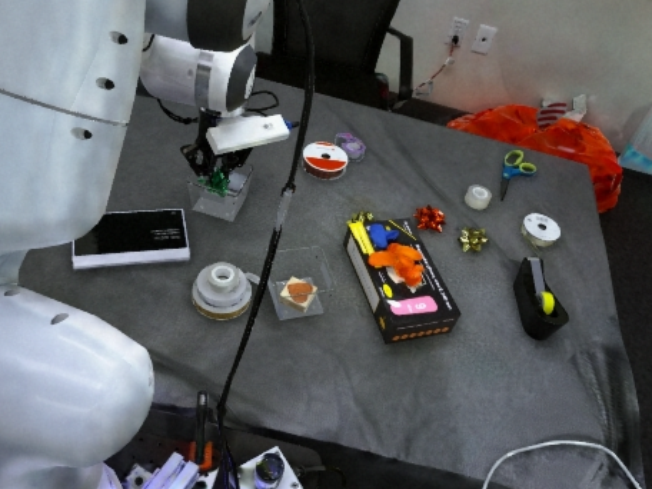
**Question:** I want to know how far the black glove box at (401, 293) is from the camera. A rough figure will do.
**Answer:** 101 centimeters

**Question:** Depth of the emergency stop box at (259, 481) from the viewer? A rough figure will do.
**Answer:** 72 centimeters

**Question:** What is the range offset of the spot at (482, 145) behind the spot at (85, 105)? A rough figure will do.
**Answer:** 110 centimeters

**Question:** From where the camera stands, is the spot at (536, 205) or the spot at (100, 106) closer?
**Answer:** The spot at (100, 106)

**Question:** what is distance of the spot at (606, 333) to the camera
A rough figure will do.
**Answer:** 110 centimeters

